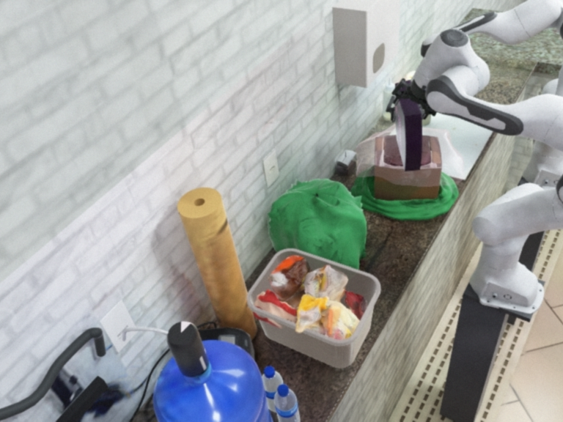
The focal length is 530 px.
the tan upright roll at (219, 258) ↔ the large blue water jug at (218, 365) distance (feet): 1
depth reading for the point at (339, 165) (feet): 8
the light grey plastic tub at (358, 283) camera range (feet): 6
